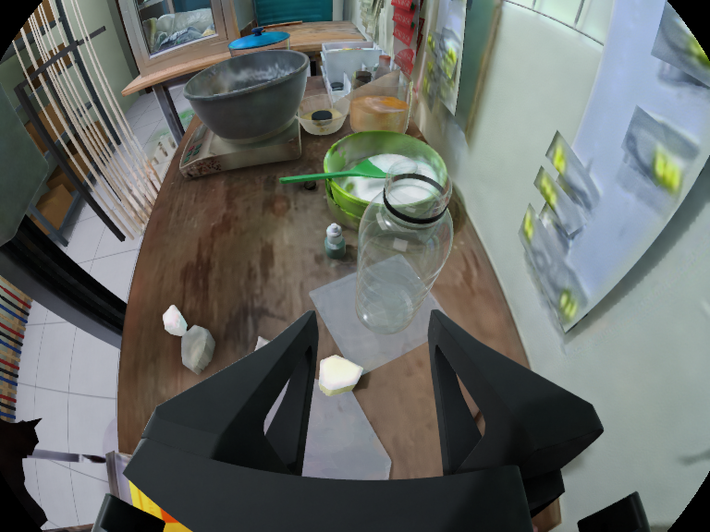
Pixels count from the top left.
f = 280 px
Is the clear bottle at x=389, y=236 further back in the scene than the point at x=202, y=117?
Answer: No
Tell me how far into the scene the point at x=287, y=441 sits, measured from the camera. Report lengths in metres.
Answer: 0.082
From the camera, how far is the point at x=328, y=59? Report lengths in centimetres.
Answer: 51.6
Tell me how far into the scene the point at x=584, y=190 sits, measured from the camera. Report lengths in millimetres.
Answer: 154
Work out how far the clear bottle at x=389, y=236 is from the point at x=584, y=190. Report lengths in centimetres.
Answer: 15.4
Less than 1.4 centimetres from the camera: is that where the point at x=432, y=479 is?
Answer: No
